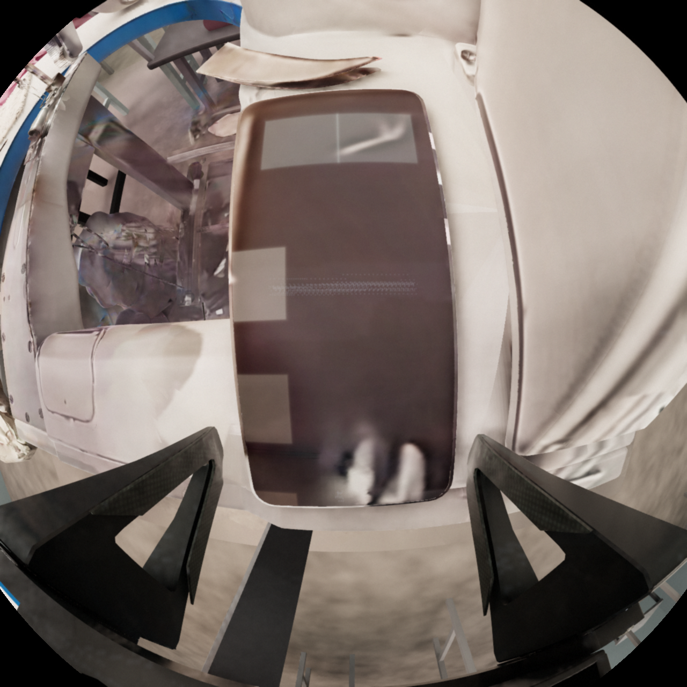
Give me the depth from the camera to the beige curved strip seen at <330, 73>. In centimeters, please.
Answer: 8.5 centimeters.
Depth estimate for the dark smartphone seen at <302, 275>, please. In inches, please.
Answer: 3.5 inches.
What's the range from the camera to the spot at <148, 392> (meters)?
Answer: 0.119 meters.
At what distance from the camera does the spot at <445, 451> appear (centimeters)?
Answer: 9.2 centimeters.
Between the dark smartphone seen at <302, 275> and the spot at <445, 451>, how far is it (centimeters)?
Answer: 7.6 centimeters.
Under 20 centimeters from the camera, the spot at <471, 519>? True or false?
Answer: True.
